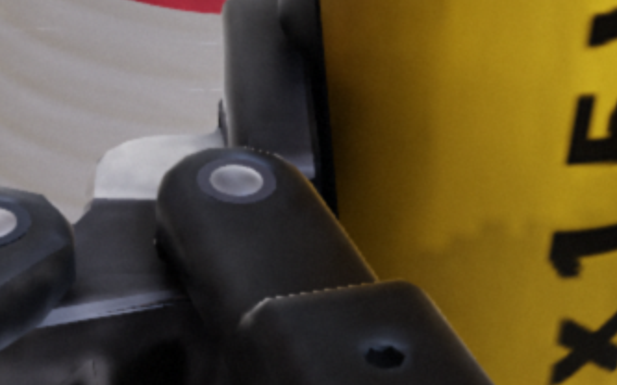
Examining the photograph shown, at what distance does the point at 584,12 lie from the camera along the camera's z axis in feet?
0.441

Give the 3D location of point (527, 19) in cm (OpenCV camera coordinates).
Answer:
(1.8, -1.4, 13.5)

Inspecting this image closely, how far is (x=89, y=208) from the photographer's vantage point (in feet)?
0.428

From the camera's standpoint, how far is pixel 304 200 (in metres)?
0.121

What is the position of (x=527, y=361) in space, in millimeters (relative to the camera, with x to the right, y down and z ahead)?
(20, 16, 154)

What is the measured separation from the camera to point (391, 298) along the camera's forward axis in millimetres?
102

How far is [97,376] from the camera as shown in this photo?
4.77 inches

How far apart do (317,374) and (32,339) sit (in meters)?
0.030

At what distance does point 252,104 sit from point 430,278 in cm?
2.4

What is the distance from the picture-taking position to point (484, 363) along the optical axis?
0.507 feet

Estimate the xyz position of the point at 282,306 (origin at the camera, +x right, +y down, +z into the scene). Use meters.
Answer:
(-0.002, 0.007, 0.101)

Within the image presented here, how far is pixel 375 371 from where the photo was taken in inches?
3.78

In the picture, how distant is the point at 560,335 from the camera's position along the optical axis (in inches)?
6.04

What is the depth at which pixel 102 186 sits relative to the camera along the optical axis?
0.133 metres
